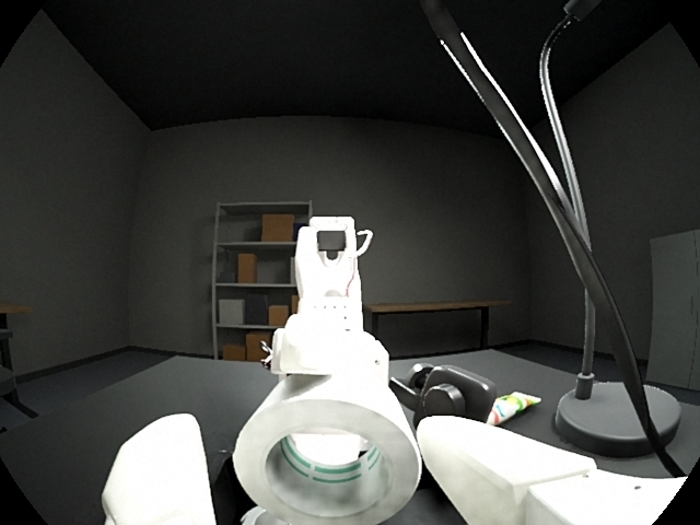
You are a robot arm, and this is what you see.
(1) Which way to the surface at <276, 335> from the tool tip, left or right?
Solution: left
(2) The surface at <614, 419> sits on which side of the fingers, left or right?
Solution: right
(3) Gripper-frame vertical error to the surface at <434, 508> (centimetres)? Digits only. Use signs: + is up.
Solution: -11.5
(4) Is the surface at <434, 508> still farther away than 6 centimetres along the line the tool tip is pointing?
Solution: yes
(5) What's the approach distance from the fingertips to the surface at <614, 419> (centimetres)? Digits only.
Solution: 9.0
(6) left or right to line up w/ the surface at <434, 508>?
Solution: right
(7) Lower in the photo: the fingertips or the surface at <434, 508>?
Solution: the surface at <434, 508>
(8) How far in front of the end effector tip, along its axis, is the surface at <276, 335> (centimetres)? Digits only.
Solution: 4.1
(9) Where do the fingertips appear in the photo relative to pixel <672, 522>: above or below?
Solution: above
